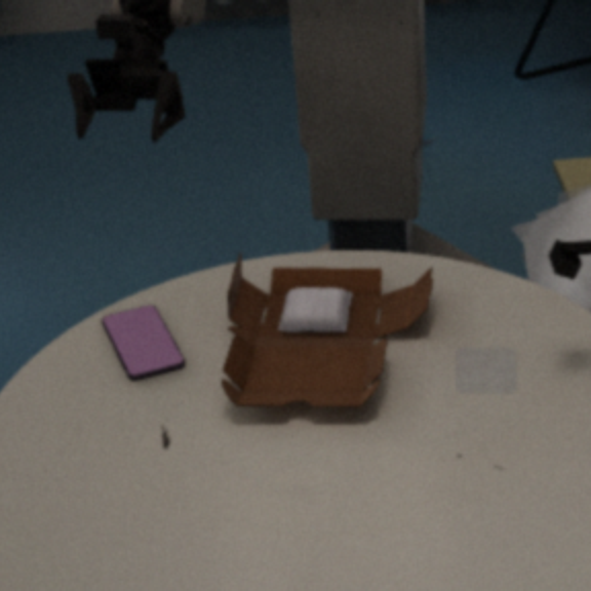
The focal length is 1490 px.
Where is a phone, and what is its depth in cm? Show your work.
Pixel: (148, 356)
Edge pixels: (117, 355), (168, 330)
Size in the image = √((168 - 117)² + (355 - 330)²) = 57 px
Physical size ≈ 7.4 cm
Distance from the camera = focal length · physical size / size in the image = 1490 · 7.4 / 57 = 193.4 cm
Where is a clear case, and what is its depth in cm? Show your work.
Pixel: (477, 366)
Edge pixels: (455, 370), (516, 370)
Size in the image = 516 - 455 = 61 px
Physical size ≈ 7.2 cm
Distance from the camera = focal length · physical size / size in the image = 1490 · 7.2 / 61 = 175.9 cm
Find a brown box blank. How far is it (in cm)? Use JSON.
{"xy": [286, 374], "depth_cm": 176.1}
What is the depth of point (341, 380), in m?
1.747
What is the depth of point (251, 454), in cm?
166.3
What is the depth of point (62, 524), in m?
1.570
